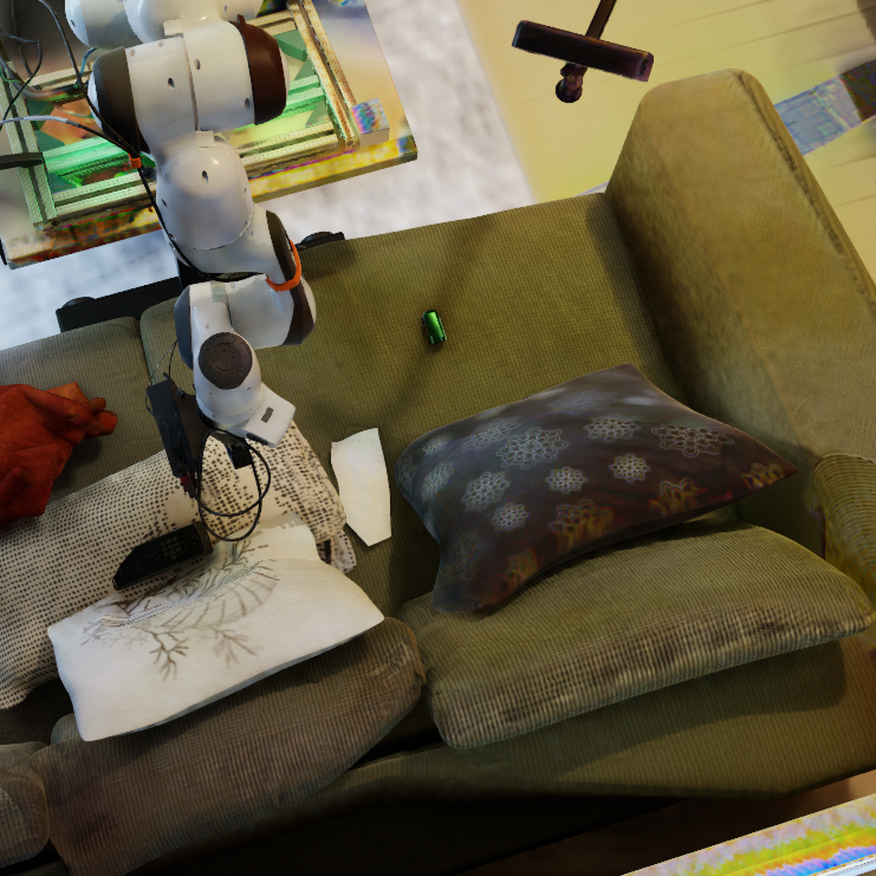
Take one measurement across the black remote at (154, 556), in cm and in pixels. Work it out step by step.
True span ≈ 14.6 cm
Endpoints: (116, 572), (208, 535)
Span in the image = √((208 - 116)² + (572 - 535)²) = 99 px
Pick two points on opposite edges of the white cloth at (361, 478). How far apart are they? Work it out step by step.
True span ≈ 18.2 cm
Endpoints: (352, 435), (375, 543)
Span in the image = √((375 - 352)² + (543 - 435)²) = 110 px
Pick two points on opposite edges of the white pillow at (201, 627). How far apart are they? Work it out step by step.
True span ≈ 39.9 cm
Endpoints: (66, 689), (335, 568)
Span in the image = √((335 - 66)² + (689 - 568)²) = 295 px
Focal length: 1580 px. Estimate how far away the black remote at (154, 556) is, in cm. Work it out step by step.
Distance = focal length × true span / span in the image = 1580 × 14.6 / 99 = 233.0 cm
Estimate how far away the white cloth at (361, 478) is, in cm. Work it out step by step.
Distance = focal length × true span / span in the image = 1580 × 18.2 / 110 = 261.4 cm
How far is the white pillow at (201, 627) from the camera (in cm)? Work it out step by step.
Distance = focal length × true span / span in the image = 1580 × 39.9 / 295 = 213.7 cm
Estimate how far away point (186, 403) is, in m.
2.140
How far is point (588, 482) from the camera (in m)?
2.225
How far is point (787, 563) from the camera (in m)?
2.113
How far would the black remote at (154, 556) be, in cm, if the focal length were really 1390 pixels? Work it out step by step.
Distance = focal length × true span / span in the image = 1390 × 14.6 / 99 = 205.0 cm
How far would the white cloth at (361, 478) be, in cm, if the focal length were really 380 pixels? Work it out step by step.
Distance = focal length × true span / span in the image = 380 × 18.2 / 110 = 62.9 cm
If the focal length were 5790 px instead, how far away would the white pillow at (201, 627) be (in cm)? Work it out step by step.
Distance = focal length × true span / span in the image = 5790 × 39.9 / 295 = 783.1 cm
